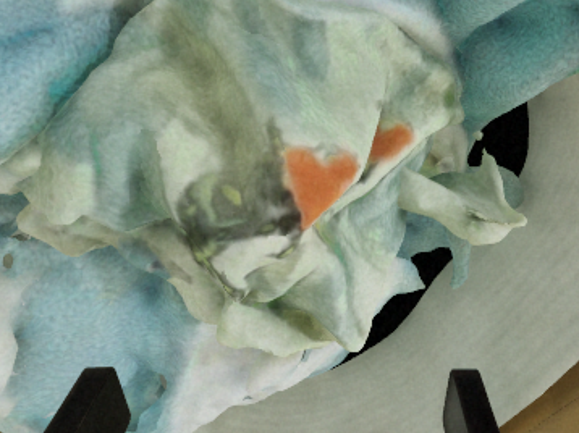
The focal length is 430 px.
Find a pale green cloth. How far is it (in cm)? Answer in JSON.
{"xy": [175, 152], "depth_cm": 15.4}
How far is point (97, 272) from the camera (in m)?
0.225
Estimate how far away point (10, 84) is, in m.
0.153
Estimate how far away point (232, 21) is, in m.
0.164
